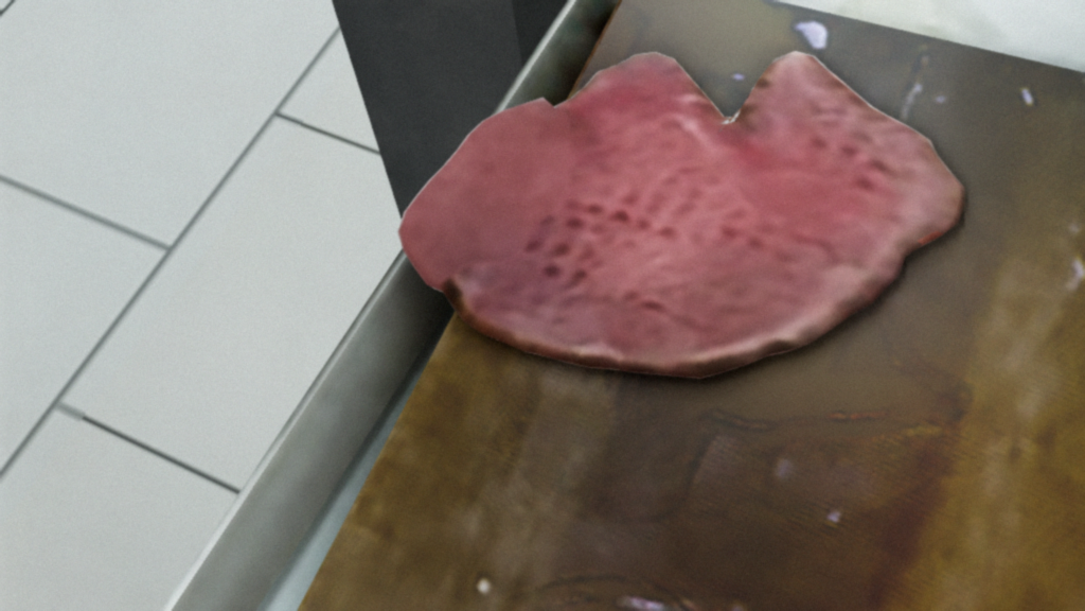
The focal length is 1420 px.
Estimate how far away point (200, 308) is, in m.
1.562
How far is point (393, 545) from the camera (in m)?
0.411
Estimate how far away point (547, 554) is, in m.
0.405
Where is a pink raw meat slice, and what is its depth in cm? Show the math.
Pixel: (732, 267)
Opposite edges: (455, 310), (903, 123)
Size in pixels = √((903 − 455)² + (310 − 123)²) = 485 px
Real size ≈ 15.9 cm
Depth = focal length × real size ÷ size in pixels = 1420 × 15.9 ÷ 485 = 46.6 cm
